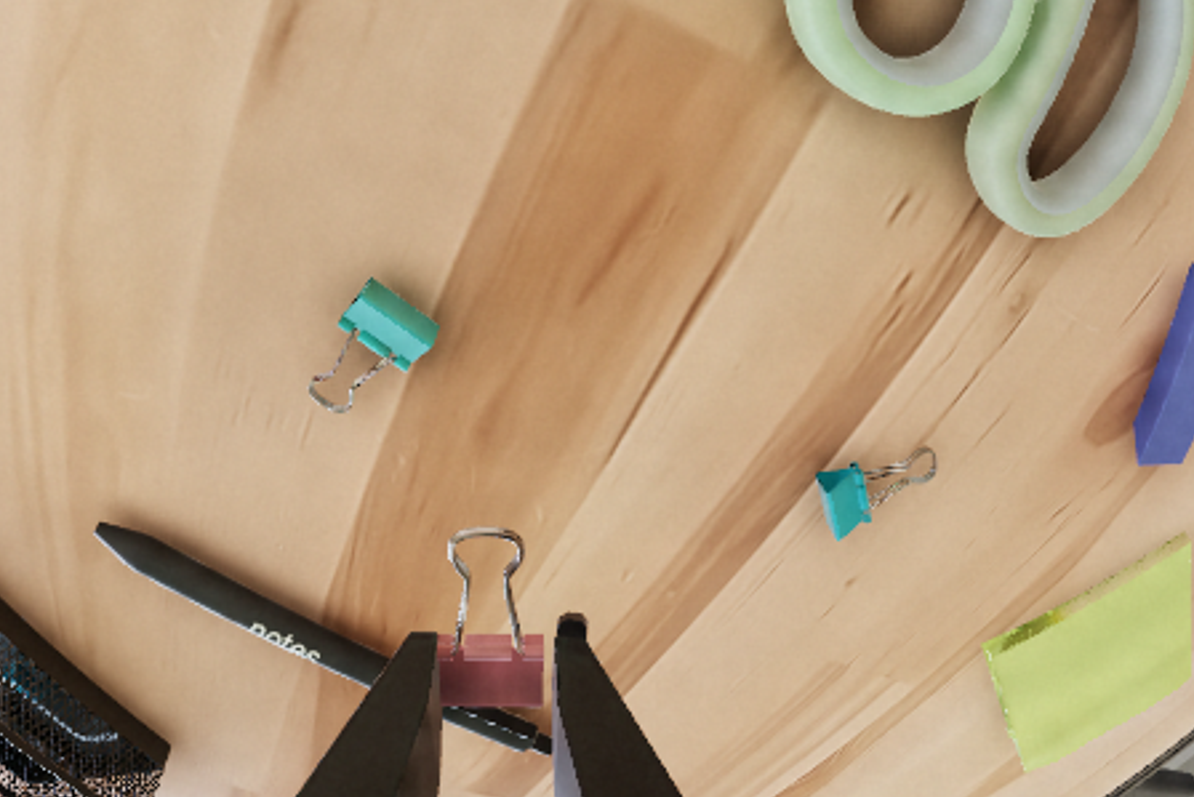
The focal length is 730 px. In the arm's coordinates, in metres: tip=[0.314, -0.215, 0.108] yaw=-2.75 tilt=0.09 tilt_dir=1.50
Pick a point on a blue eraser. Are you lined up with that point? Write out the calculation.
Blue eraser: at (1155, 430)
Spot straight below the gripper: (503, 425)
Gap right in the image ≈ 0.155 m
Gap up in the image ≈ 0.013 m
Image right, in the arm's axes = (cos(yaw), sin(yaw)) = (cos(-2.75), sin(-2.75)) = (-0.924, -0.382)
Image up, in the arm's axes = (-sin(yaw), cos(yaw)) = (0.382, -0.924)
Move = gap right · image right + gap up · image up = 0.155 · (-0.924, -0.382) + 0.013 · (0.382, -0.924) = (-0.138, -0.071) m
Goal = tip + move = (0.314, -0.215) + (-0.138, -0.071) = (0.176, -0.286) m
Distance to move = √((-0.138)² + (-0.071)²) = 0.155 m
Lined up (within 0.02 m)? 0.155 ≥ 0.02, so no
